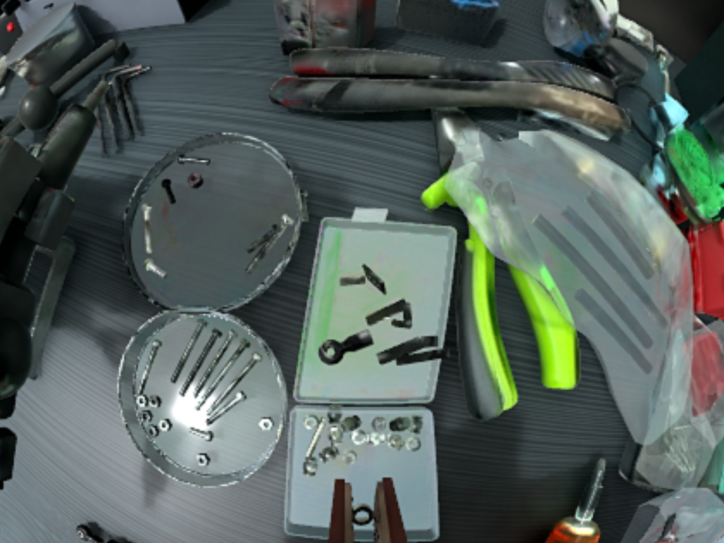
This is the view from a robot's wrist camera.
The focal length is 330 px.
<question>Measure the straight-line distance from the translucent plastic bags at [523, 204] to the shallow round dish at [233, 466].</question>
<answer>Around 0.154 m, point to point.</answer>
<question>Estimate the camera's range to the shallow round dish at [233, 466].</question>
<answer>Its depth is about 0.112 m.</answer>
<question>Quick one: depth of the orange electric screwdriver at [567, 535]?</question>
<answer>Its depth is about 0.094 m.</answer>
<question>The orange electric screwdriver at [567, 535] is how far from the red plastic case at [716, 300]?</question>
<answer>~0.146 m</answer>
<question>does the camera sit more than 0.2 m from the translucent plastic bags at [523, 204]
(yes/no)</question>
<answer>No</answer>
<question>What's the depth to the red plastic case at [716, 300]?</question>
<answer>Approximately 0.111 m.</answer>
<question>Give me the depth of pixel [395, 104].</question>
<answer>It's roughly 0.144 m from the lens.</answer>
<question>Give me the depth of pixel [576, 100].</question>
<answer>Estimated at 0.146 m.</answer>
